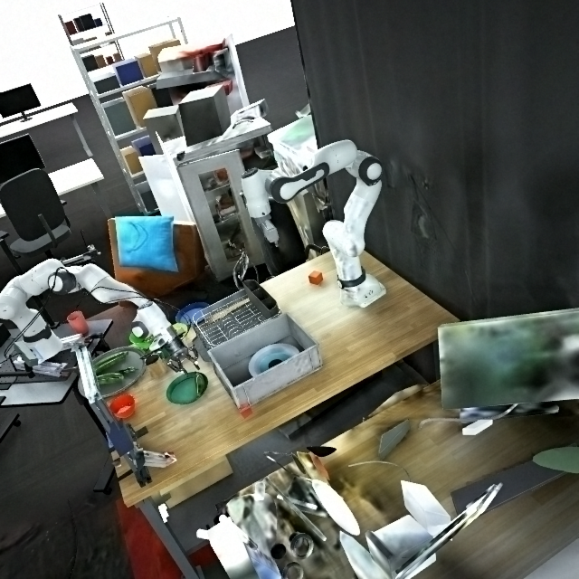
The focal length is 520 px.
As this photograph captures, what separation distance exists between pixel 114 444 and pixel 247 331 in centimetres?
72.8

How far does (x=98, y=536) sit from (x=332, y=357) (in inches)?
61.14

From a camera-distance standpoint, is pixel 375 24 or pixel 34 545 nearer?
pixel 375 24

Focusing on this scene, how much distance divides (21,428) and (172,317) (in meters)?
1.273

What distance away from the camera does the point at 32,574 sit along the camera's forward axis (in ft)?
8.364

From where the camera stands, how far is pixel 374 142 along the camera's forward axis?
2.366 metres

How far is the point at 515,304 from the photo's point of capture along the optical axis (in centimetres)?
200.2

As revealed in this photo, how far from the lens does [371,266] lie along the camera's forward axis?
2695 millimetres

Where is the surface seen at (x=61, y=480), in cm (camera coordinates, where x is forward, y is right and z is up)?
(299.1, -129.9, -109.2)

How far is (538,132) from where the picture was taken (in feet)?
5.120

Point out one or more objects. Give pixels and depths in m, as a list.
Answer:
- utensil holder [269, 312]: 2.318 m
- red-orange bowl [123, 399]: 2.229 m
- green plate [185, 384]: 2.268 m
- grey dish rack [216, 309]: 2.538 m
- grey plastic bin [260, 386]: 2.070 m

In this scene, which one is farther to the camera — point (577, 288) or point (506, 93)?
point (577, 288)

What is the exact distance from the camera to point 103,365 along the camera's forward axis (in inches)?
97.05

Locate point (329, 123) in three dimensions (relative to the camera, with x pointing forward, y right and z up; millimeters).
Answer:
(2662, 205, 843)

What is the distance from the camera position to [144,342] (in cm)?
257.8

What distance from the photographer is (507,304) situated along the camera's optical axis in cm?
202.4

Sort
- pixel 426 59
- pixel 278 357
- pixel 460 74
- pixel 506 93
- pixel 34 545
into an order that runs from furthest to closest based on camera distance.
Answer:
1. pixel 34 545
2. pixel 278 357
3. pixel 426 59
4. pixel 460 74
5. pixel 506 93

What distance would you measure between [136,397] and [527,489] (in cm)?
155.7
